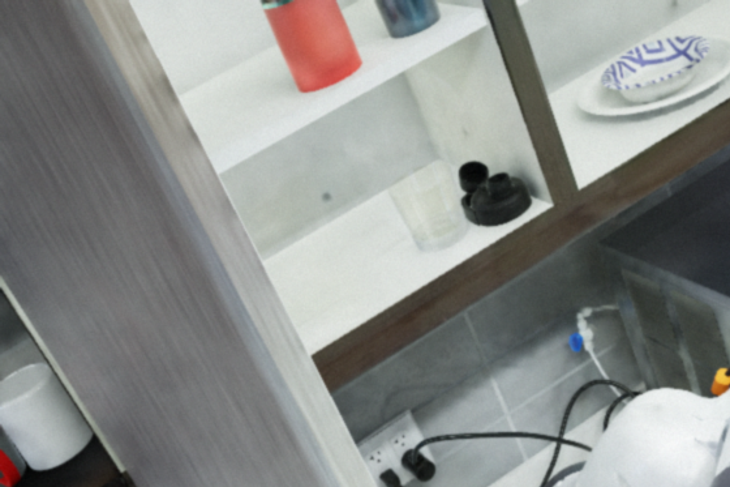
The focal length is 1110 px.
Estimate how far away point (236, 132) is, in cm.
117.8
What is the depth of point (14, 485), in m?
1.263
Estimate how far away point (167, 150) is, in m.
0.511
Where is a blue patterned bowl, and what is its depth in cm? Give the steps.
Location: (657, 76)
Edges: (606, 86), (706, 53)
Apparent size = sqrt((706 - 606)^2 + (86 - 53)^2) = 105 px
Real size: about 13.4 cm
Depth = focal length * real size / apparent size = 1110 * 13.4 / 105 = 141.7 cm
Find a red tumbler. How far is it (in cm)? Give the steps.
Location: (330, 43)
Edges: (280, 49), (345, 21)
Apparent size = sqrt((345 - 280)^2 + (49 - 21)^2) = 71 px
Real size: about 7.5 cm
Depth = focal length * real size / apparent size = 1110 * 7.5 / 71 = 117.3 cm
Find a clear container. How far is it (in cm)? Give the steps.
Location: (420, 208)
Edges: (415, 168), (442, 249)
Apparent size = sqrt((442 - 415)^2 + (249 - 168)^2) = 85 px
Real size: about 11.0 cm
Depth = focal length * real size / apparent size = 1110 * 11.0 / 85 = 143.6 cm
